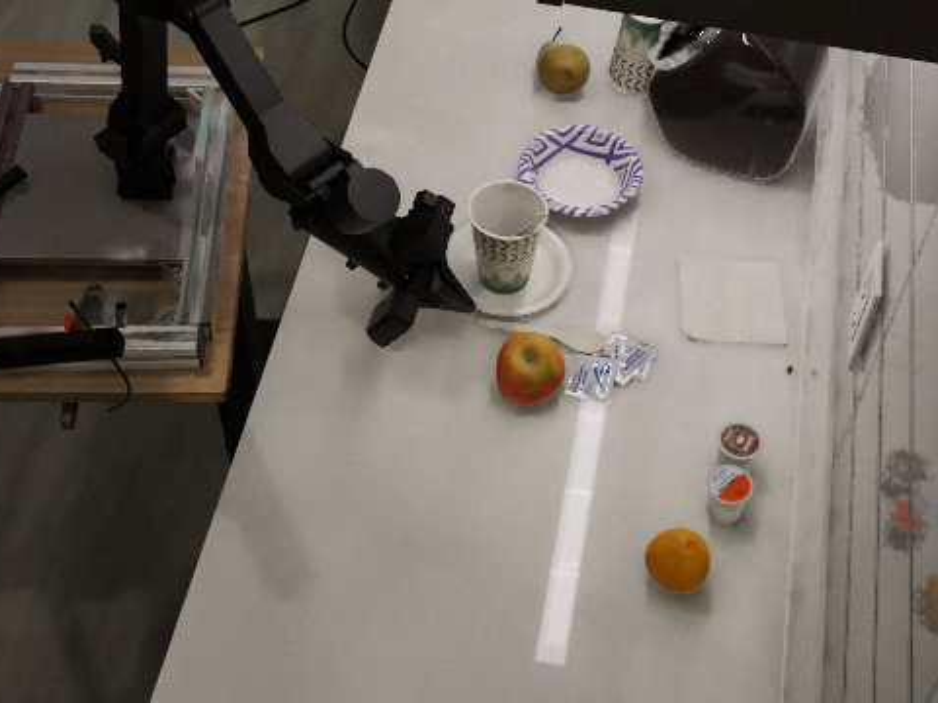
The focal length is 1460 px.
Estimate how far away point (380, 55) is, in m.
1.90
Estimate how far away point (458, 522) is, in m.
1.49
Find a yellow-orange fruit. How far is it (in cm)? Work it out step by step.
Pixel: (669, 561)
Edge pixels: (645, 560), (711, 560)
Size in pixels = 711 - 645 = 66 px
Physical size ≈ 6.5 cm
Depth = focal length · physical size / size in pixels = 1460 · 6.5 / 66 = 143.8 cm
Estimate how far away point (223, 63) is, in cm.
145.9
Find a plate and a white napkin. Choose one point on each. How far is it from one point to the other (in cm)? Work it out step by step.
Plate: at (589, 170), depth ≈ 180.8 cm
White napkin: at (757, 301), depth ≈ 170.2 cm
Offset across the image ≈ 25.8 cm
Depth offset = 180.8 - 170.2 = 10.6 cm
Distance = √(offset across the image² + depth offset²) = √(25.8² + 10.6²) = 27.9 cm
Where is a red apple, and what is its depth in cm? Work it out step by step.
Pixel: (538, 372)
Edge pixels: (531, 331), (531, 404)
Size in pixels = 404 - 331 = 73 px
Physical size ≈ 7.7 cm
Depth = focal length · physical size / size in pixels = 1460 · 7.7 / 73 = 154.0 cm
